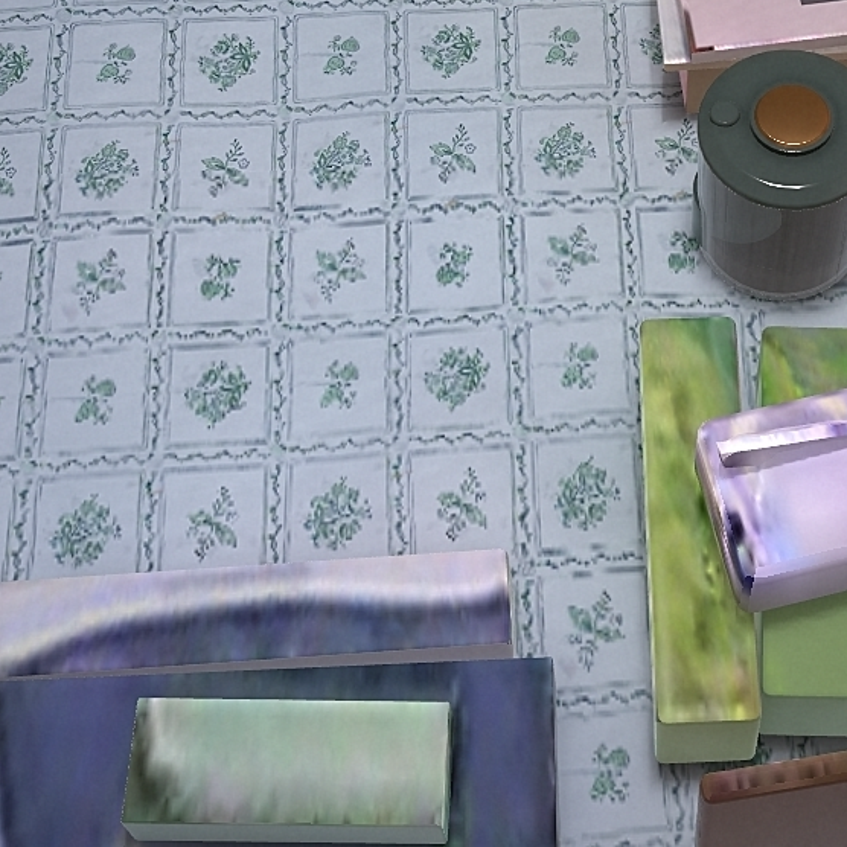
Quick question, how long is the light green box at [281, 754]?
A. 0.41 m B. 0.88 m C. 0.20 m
C
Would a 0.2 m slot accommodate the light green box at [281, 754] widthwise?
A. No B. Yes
B
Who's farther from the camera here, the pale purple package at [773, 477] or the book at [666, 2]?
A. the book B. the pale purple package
A
